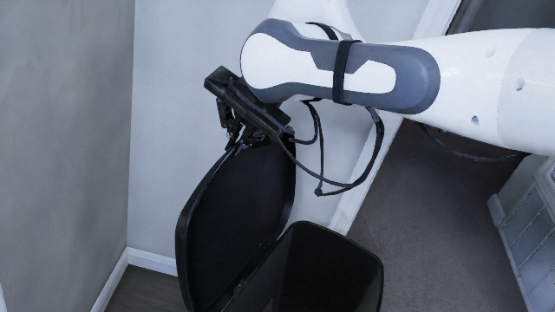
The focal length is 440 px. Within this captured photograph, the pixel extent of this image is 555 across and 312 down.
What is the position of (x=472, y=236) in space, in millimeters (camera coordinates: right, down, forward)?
(921, 379, 2073)

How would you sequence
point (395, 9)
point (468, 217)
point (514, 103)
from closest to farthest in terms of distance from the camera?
point (514, 103) < point (395, 9) < point (468, 217)

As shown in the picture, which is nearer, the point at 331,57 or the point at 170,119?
the point at 331,57

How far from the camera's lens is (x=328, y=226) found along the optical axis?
1.287 meters

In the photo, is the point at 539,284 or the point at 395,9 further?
the point at 539,284

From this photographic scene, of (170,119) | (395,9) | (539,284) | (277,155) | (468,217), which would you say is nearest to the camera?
(395,9)

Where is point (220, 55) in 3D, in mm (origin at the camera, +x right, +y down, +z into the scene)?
(-132, -233, 1020)

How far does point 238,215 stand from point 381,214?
51.43 inches

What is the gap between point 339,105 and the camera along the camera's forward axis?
1.052 meters

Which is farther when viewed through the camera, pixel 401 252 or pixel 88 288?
pixel 401 252

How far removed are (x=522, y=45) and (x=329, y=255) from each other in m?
0.814

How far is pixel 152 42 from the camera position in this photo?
1.026m

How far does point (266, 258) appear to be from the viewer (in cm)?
96.8

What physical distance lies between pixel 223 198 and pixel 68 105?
1.077ft

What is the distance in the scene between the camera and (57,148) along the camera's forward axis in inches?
31.63

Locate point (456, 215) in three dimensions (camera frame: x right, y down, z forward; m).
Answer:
(0.887, 0.294, 2.170)

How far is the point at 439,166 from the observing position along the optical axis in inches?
97.55

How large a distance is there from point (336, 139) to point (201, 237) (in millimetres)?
476

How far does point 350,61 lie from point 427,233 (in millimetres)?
1759

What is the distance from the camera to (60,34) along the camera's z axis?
0.706 meters

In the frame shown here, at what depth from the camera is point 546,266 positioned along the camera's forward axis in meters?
1.743

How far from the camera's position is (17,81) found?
629 mm

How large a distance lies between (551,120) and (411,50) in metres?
0.127
